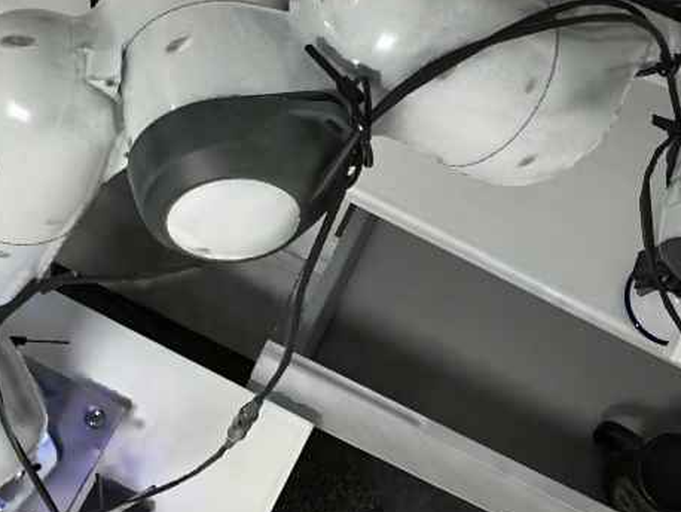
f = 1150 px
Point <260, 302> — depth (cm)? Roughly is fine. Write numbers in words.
One hundred fifty-seven centimetres.
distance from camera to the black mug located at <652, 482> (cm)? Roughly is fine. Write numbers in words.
One hundred twenty centimetres.
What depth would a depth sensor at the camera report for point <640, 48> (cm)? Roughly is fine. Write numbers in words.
Sixty-nine centimetres.
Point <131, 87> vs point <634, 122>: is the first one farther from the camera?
Nope.
